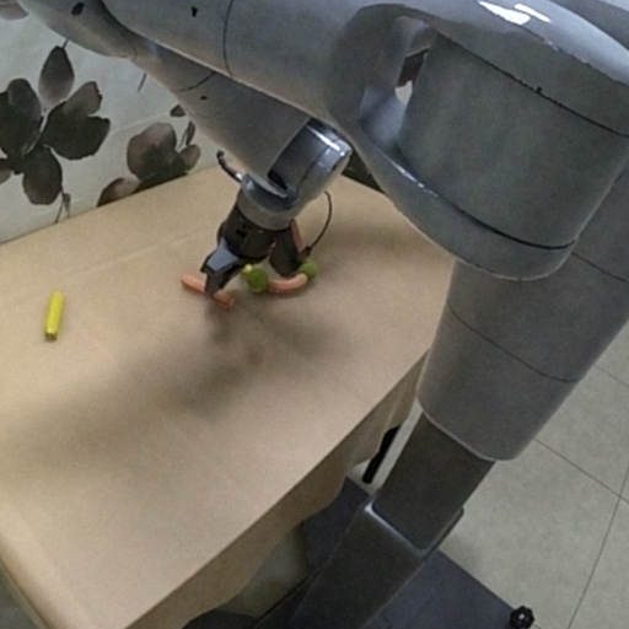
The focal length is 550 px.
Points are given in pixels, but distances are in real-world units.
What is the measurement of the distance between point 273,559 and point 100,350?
2.698ft

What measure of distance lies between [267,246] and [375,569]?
0.470 metres

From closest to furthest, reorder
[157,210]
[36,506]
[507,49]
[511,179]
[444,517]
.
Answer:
[507,49], [511,179], [36,506], [444,517], [157,210]

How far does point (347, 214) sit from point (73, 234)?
1.688ft

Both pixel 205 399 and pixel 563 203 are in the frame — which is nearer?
pixel 563 203

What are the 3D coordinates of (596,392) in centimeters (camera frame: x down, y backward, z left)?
(31.0, -196.8, -112.2)

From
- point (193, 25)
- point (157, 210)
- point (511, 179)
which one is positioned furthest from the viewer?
point (157, 210)

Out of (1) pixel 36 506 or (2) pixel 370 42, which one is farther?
(1) pixel 36 506

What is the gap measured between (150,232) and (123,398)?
36.9 centimetres

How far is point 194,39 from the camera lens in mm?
257

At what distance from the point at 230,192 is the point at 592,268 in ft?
2.644

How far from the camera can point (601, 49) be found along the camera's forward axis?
180 mm

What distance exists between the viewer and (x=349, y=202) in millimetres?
1098

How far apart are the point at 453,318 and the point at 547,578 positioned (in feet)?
4.053

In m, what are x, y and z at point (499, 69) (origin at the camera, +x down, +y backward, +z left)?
(-0.095, -0.197, -0.078)

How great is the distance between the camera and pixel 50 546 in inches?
17.24

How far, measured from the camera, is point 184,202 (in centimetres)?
97.8

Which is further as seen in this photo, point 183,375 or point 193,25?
point 183,375

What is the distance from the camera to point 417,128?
0.241 meters

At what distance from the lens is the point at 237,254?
0.665 meters

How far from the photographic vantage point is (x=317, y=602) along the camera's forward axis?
0.867m

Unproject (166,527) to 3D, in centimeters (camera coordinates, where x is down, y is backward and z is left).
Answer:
(20.8, -48.8, 13.5)

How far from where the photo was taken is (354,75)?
24.0 cm
